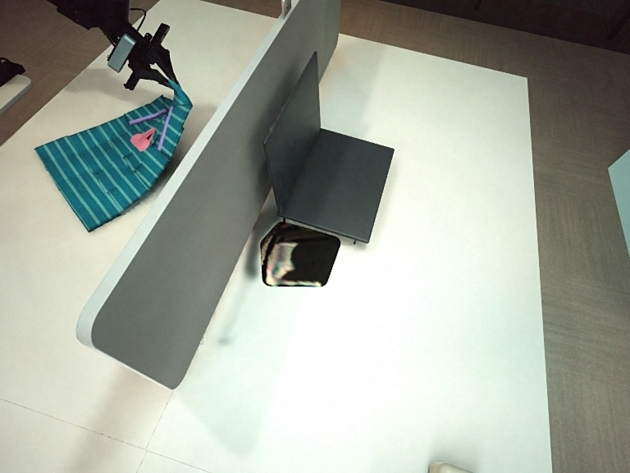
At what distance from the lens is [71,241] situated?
31.69 inches

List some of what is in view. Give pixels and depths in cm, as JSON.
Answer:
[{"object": "dark grey l-shaped panels", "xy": [308, 167], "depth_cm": 91.5}]

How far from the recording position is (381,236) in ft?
2.875

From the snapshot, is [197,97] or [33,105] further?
[33,105]

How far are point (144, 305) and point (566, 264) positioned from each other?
1973mm

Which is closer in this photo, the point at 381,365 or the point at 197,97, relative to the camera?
the point at 381,365

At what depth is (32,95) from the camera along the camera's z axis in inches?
82.93

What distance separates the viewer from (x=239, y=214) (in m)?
0.733

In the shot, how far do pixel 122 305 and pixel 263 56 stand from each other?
1.619 ft

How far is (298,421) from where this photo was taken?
25.61 inches

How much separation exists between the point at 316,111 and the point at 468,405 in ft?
2.449

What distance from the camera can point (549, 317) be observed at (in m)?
1.618

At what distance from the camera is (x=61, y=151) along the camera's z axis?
36.47 inches

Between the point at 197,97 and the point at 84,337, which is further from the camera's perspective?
the point at 197,97

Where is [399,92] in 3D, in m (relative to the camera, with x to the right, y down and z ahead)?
(0.279, -0.478, 1.183)

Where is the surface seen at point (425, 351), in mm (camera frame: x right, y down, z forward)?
(228, 237, 737)

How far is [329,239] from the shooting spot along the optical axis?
0.859 meters

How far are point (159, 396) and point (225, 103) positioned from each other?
534 mm
